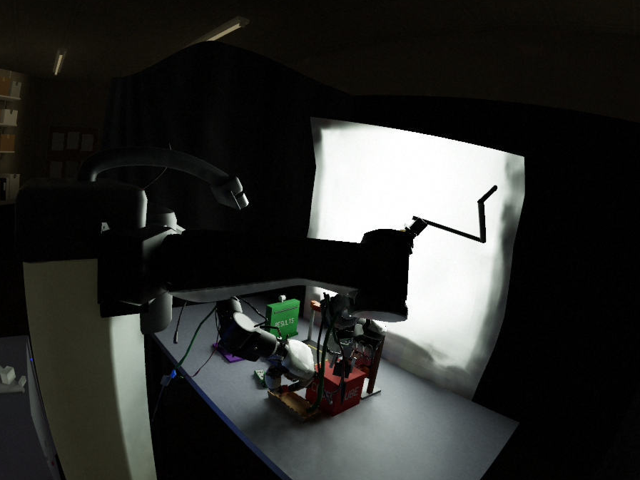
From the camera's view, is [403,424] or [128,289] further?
[403,424]

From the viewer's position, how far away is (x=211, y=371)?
941 millimetres

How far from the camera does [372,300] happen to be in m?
0.37

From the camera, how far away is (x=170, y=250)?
46.5 centimetres

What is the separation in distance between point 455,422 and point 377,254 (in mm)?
701

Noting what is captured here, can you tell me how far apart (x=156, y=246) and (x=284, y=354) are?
0.41 metres

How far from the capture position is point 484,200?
83.3 centimetres

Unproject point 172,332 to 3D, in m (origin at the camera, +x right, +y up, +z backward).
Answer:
(-0.502, -0.311, -1.135)

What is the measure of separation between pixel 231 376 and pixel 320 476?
42.2cm

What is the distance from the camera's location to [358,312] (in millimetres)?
377

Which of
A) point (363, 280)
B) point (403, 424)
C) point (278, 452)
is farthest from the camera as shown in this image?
point (403, 424)

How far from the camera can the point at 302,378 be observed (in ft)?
2.57

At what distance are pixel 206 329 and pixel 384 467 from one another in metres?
0.79

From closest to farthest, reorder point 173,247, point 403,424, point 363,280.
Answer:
point 363,280 → point 173,247 → point 403,424

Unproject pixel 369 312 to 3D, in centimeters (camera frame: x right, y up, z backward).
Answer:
(5.2, -7.5, -36.9)

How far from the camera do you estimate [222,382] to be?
0.89 metres

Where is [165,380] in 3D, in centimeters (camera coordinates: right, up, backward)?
(-40.2, -36.4, -83.2)

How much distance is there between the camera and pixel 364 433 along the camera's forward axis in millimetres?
760

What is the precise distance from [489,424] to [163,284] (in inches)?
34.15

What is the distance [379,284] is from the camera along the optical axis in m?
0.37

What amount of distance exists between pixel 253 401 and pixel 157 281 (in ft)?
1.68

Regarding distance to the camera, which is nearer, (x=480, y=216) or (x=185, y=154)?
(x=185, y=154)

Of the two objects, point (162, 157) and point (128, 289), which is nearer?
point (128, 289)
